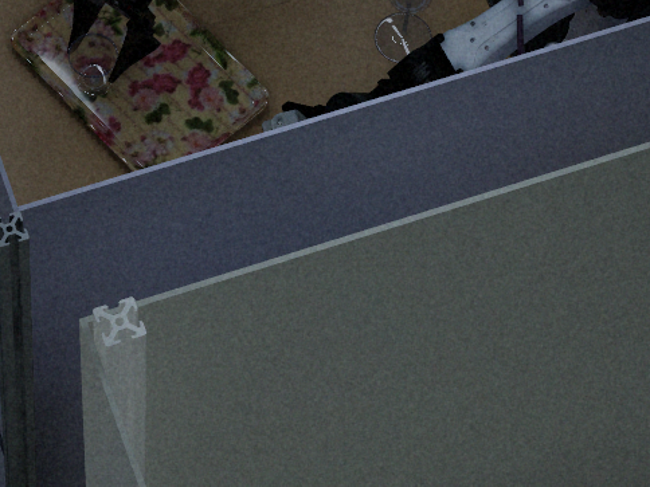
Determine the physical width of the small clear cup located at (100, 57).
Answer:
My estimate is 0.06 m.
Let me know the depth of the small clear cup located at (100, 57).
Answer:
Approximately 4.02 m.
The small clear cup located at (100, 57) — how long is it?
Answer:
Estimated 0.08 m.
